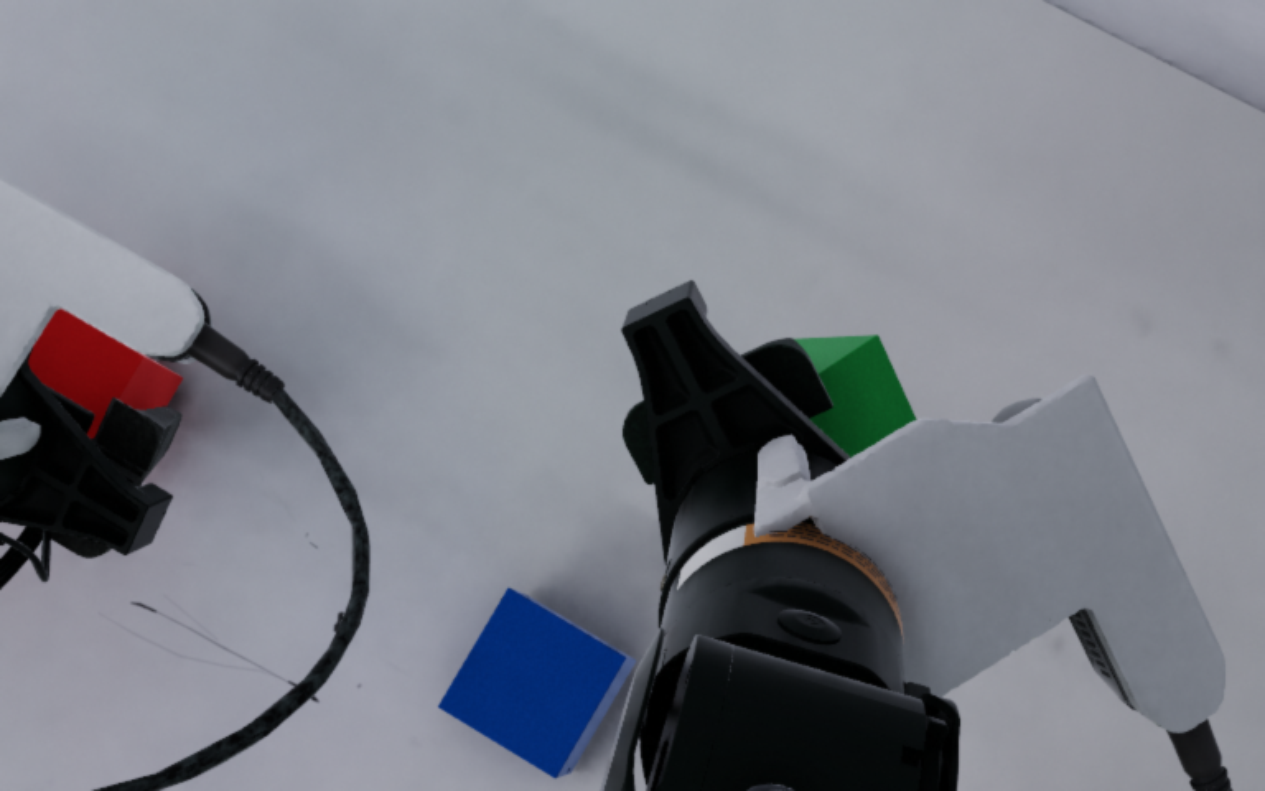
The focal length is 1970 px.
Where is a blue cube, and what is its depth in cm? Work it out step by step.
Pixel: (536, 651)
Edges: (500, 745), (573, 623)
Size in the image = sqrt((573 - 500)**2 + (745 - 623)**2) = 142 px
Real size ~ 5.0 cm
Depth = focal length * real size / size in the image = 1970 * 5.0 / 142 = 69.4 cm
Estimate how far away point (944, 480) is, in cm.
46.4
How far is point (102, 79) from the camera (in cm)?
79.5
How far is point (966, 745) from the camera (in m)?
0.729
